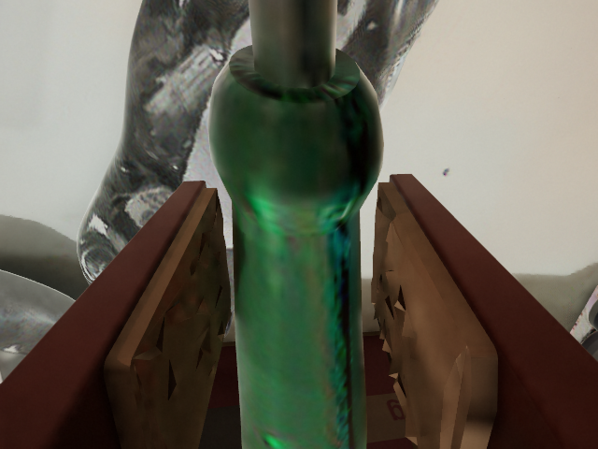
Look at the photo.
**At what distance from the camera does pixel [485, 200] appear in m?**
Roughly 0.373 m from the viewpoint.

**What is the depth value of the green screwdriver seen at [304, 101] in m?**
It's 0.041 m away.

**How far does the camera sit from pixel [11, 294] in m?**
0.267 m or so.

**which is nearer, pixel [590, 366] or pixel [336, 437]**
Pixel [590, 366].

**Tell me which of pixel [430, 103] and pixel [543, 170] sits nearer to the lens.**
Pixel [430, 103] is nearer the lens.

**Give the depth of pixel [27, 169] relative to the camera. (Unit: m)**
The depth is 0.270 m.

